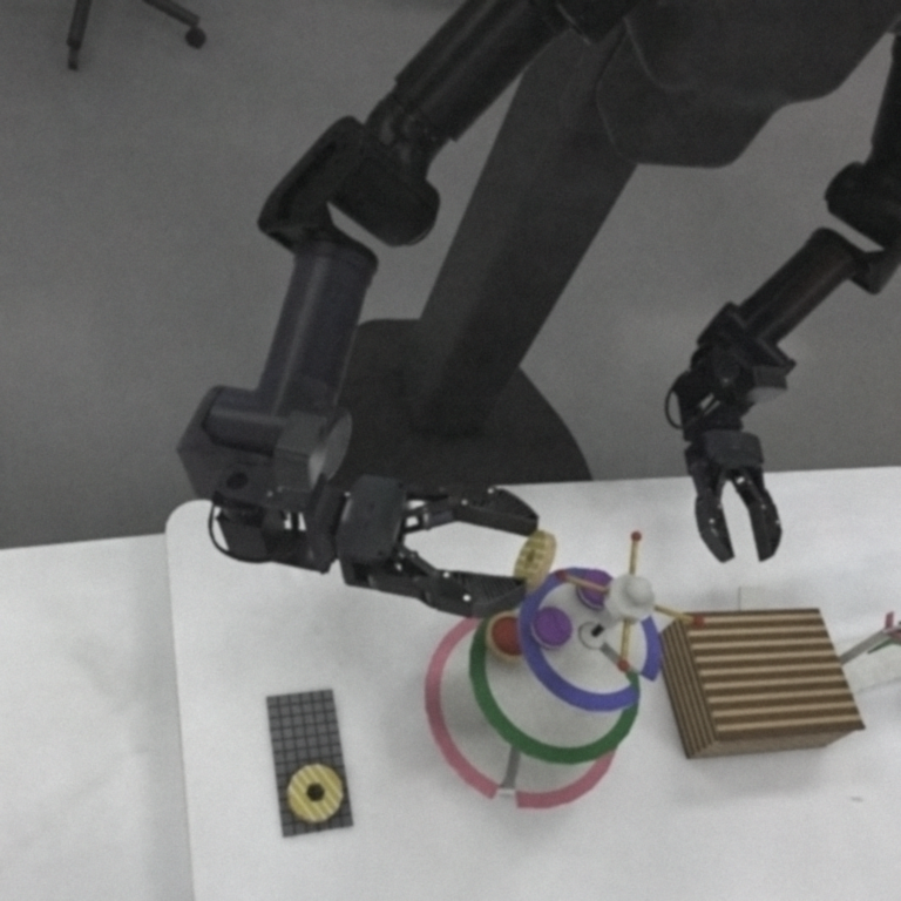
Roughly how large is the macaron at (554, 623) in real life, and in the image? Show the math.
True size: about 3.8 cm
Opposite edges: (536, 642), (565, 613)
Size in pixels = sqrt((565 - 536)^2 + (642 - 613)^2) = 41 px
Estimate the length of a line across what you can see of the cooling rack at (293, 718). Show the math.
True size: about 14.3 cm
Opposite edges: (300, 692), (318, 831)
Size in pixels = sqrt((318 - 300)^2 + (831 - 692)^2) = 140 px
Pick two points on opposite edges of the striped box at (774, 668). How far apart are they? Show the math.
True size: about 21.4 cm
Opposite edges: (668, 699), (836, 651)
Size in pixels = sqrt((836 - 668)^2 + (699 - 651)^2) = 175 px
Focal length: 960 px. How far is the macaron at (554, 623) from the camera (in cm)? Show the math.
Depth = focal length * true size / size in pixels = 960 * 3.8 / 41 = 89.0 cm
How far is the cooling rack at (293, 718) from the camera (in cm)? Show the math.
Depth = focal length * true size / size in pixels = 960 * 14.3 / 140 = 98.1 cm
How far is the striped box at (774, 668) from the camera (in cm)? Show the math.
Depth = focal length * true size / size in pixels = 960 * 21.4 / 175 = 117.4 cm
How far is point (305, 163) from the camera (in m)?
0.904
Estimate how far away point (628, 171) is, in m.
1.360
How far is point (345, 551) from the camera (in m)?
0.788
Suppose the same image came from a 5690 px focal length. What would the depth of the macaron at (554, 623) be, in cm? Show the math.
Depth = focal length * true size / size in pixels = 5690 * 3.8 / 41 = 527.4 cm
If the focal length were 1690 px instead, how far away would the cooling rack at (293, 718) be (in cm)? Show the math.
Depth = focal length * true size / size in pixels = 1690 * 14.3 / 140 = 172.6 cm
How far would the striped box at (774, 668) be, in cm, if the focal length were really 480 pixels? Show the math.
Depth = focal length * true size / size in pixels = 480 * 21.4 / 175 = 58.7 cm
